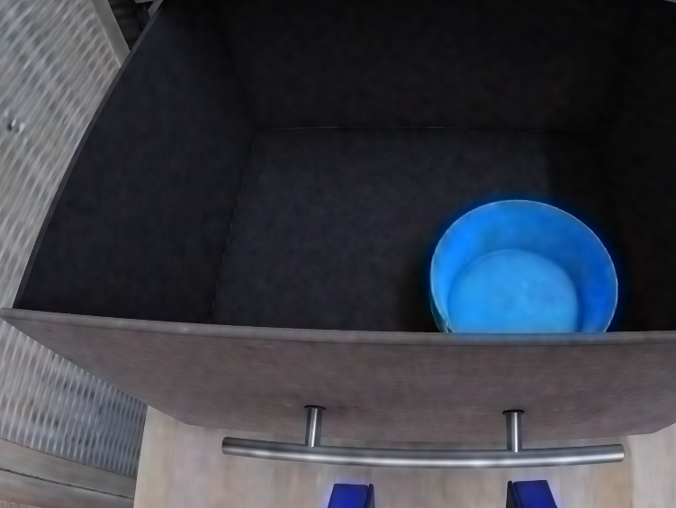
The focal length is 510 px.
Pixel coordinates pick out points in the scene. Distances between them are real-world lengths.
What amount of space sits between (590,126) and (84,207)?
411mm

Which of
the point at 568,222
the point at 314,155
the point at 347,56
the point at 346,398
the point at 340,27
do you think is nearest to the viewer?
the point at 346,398

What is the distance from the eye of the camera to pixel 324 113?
1.495ft

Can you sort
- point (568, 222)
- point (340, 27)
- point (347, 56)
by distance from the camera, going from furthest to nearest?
point (347, 56) → point (340, 27) → point (568, 222)

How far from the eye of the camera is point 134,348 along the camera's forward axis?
187 millimetres

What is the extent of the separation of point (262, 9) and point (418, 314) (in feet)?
0.844

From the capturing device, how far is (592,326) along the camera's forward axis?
0.286 meters

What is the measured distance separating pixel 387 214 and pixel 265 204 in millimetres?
105

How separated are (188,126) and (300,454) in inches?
9.00

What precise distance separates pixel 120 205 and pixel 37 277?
0.248 ft

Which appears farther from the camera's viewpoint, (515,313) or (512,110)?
(512,110)

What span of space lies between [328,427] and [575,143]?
32.7cm

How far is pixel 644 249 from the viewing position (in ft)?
1.038

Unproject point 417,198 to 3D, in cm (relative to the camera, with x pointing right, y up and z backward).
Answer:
(6.4, 4.5, -41.5)

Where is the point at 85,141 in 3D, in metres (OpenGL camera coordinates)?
(-0.126, 0.054, -0.230)

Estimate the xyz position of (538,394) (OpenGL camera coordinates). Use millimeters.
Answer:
(82, -59, -197)

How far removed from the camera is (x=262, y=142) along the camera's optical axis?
0.473 m

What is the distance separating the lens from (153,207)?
0.990ft

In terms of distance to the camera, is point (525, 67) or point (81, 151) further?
point (525, 67)

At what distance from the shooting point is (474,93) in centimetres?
40.9

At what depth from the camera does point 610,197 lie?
0.387m

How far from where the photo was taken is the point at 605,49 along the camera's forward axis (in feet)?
1.124
